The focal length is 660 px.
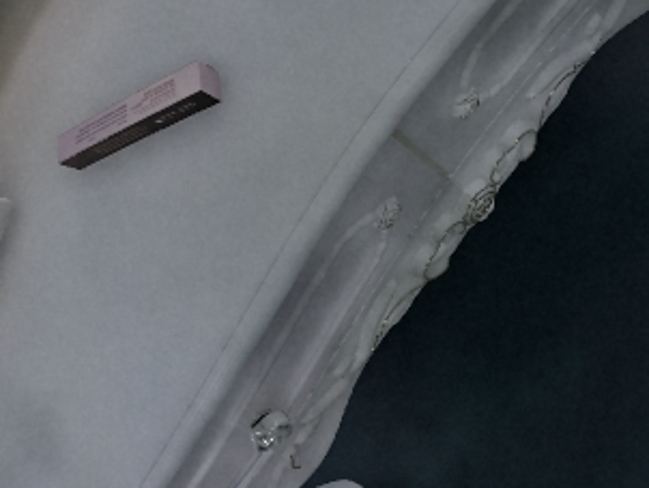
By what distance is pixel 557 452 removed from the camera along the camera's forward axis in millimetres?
939

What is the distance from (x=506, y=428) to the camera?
98.5 cm

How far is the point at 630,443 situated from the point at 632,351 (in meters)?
0.136

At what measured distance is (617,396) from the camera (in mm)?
912

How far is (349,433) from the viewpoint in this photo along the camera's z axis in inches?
43.73

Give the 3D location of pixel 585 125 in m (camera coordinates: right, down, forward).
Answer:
(0.425, -0.198, 1.005)

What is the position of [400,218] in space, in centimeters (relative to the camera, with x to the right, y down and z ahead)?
(5.1, -1.8, 43.6)

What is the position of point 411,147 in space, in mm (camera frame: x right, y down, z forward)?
(53, -59, 394)

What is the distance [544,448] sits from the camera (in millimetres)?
950

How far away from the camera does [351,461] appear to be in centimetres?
109.9

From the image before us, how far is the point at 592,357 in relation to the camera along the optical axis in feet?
3.092

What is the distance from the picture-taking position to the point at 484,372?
1.019 meters

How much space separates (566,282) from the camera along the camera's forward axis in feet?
3.223
